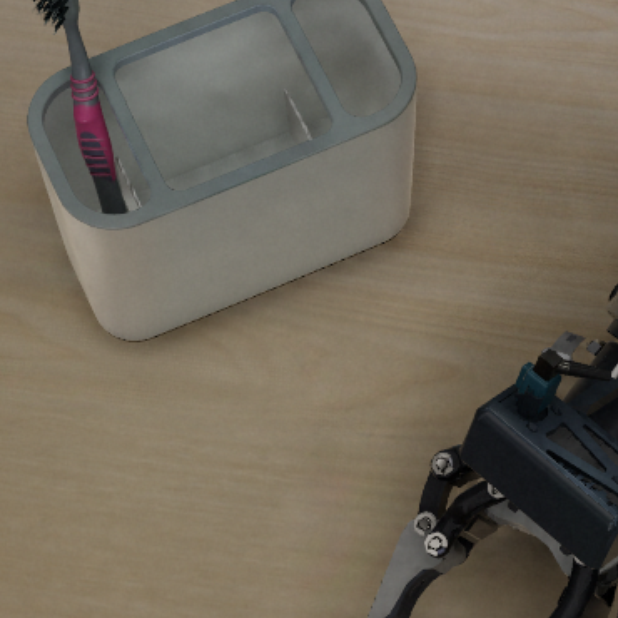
From the viewpoint of this photo, the white toothbrush holder seen at (261, 89) is 1.29 m away.
Looking through the camera, the spot at (137, 369) is about 1.28 m away.
The distance separating the white toothbrush holder seen at (261, 89) and the spot at (460, 117) is roughly 0.10 m.
The estimated depth of the spot at (460, 117) from the camera is 1.33 m.
Judging by eye, the spot at (156, 27) is 1.36 m from the camera.
The distance from the spot at (137, 369) to the spot at (433, 117) is 0.17 m.
Looking through the camera, the spot at (478, 560) is about 1.24 m away.
The spot at (304, 408) and the spot at (478, 560) sit about 0.10 m from each other.
